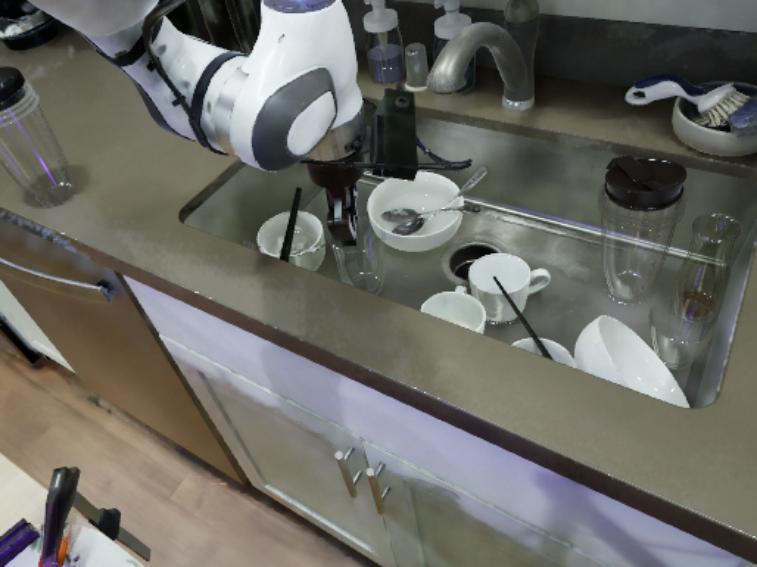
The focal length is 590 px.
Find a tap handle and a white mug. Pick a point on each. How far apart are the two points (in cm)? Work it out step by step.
Tap handle: at (519, 8), depth ≈ 81.2 cm
White mug: at (502, 267), depth ≈ 87.1 cm
Gap in the image plane ≈ 36.0 cm
Depth gap = 87.1 - 81.2 = 5.9 cm
Straight-line distance = √(gap in the image plane² + depth gap²) = √(36.0² + 5.9²) = 36.5 cm
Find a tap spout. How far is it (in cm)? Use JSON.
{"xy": [497, 40], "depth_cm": 78.7}
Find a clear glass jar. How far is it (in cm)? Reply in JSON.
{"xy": [706, 270], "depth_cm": 74.6}
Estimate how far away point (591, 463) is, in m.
0.518
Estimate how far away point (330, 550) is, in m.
1.382
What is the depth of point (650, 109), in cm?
87.6
